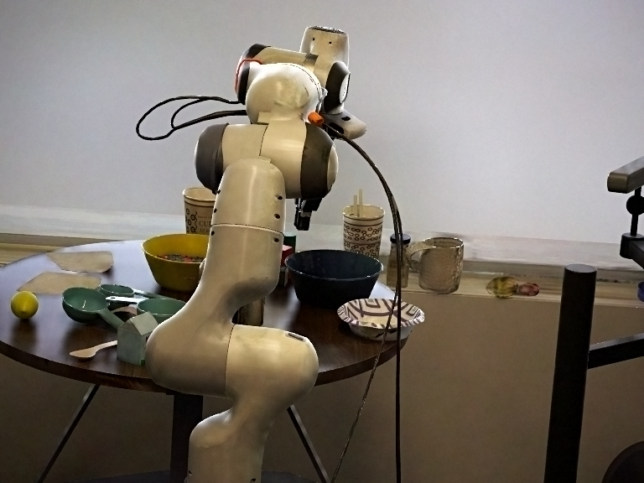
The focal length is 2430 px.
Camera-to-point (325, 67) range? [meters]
4.03

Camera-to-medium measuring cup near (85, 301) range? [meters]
4.16

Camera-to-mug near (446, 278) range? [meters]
4.97

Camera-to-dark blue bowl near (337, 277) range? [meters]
4.38

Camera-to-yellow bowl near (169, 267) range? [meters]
4.28

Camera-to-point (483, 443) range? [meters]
5.09

